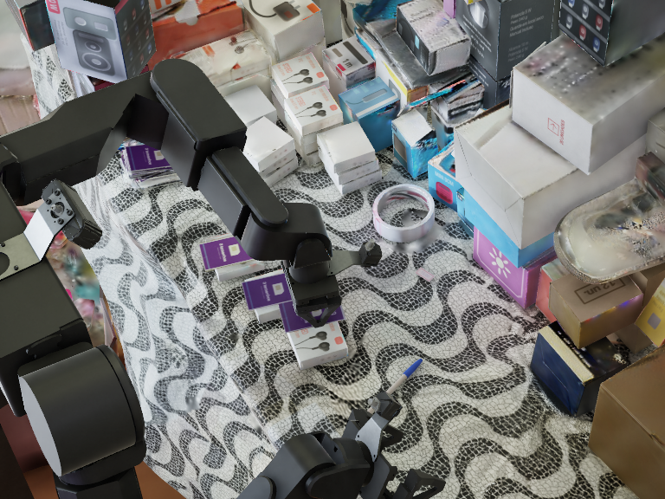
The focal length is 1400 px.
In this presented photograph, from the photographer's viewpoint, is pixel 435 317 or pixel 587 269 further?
pixel 435 317

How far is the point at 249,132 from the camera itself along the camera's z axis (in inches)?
90.48

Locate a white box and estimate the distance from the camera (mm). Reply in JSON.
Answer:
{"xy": [577, 108], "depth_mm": 1841}

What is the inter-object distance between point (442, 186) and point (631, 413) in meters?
0.57

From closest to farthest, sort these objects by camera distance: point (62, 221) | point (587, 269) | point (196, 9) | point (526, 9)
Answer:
point (62, 221) → point (587, 269) → point (526, 9) → point (196, 9)

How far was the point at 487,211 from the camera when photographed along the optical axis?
2011 millimetres

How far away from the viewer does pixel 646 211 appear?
195.0cm

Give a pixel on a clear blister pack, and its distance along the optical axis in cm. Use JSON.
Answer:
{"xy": [610, 252], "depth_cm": 190.8}

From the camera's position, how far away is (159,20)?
231.8 centimetres

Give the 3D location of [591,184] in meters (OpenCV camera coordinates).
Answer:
(0.363, -0.091, 1.952)

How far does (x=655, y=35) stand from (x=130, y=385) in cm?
87.3

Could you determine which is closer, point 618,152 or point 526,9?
point 618,152

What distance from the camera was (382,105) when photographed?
7.545 feet

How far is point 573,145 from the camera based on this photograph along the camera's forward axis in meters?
1.88

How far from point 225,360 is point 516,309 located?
450 millimetres

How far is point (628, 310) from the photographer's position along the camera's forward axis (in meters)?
1.94

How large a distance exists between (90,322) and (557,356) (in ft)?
4.20

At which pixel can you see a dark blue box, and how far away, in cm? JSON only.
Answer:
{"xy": [574, 390], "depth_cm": 195.3}

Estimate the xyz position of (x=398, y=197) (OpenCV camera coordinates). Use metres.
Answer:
(0.108, -0.084, 2.281)

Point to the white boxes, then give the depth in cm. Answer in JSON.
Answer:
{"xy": [334, 145], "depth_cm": 226.5}

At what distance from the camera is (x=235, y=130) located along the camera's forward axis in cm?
194.0
